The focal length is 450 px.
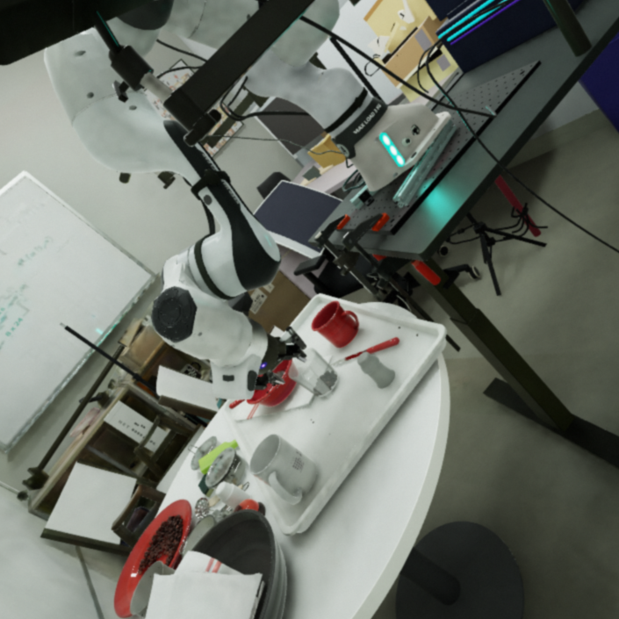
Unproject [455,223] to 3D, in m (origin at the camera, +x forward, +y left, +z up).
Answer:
(0.741, -0.240, 0.141)

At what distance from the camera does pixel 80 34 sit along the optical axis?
585mm

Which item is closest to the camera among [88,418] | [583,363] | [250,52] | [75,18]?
[75,18]

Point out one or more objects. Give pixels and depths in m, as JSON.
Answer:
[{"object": "mug", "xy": [269, 457], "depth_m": 0.857}, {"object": "red plate", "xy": [141, 546], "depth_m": 1.128}, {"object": "clear plastic container", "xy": [321, 385], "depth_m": 0.926}, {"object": "dark blue equipment", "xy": [475, 53], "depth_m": 1.155}, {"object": "white cloth", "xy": [183, 615], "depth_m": 0.696}]

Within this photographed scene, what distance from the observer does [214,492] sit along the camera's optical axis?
107.9cm

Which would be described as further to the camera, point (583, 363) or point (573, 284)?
point (573, 284)

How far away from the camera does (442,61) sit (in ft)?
6.582

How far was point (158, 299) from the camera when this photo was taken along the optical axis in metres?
0.600

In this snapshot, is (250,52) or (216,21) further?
(216,21)

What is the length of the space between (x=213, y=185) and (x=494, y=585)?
3.976 feet

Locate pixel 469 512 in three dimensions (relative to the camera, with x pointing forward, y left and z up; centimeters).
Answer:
(138.7, -49.3, -62.6)

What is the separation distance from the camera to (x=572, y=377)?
1.433 m

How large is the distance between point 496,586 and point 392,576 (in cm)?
77.3

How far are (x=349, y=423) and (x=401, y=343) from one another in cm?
19.0

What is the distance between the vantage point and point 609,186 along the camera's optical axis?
191.7cm

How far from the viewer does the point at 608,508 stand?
3.660ft

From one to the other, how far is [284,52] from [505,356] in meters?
0.859

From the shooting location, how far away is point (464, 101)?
3.487ft
